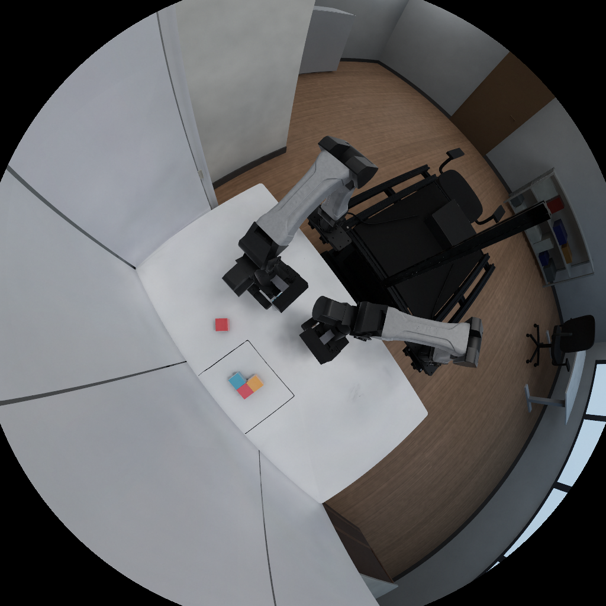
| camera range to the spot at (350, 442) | 0.720 meters |
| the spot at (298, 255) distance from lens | 0.785 meters |
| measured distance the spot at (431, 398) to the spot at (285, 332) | 1.624 meters |
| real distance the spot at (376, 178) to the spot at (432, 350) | 1.778 meters |
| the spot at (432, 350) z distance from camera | 0.655 meters |
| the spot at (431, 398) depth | 1.600 meters |
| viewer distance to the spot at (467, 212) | 1.360 meters |
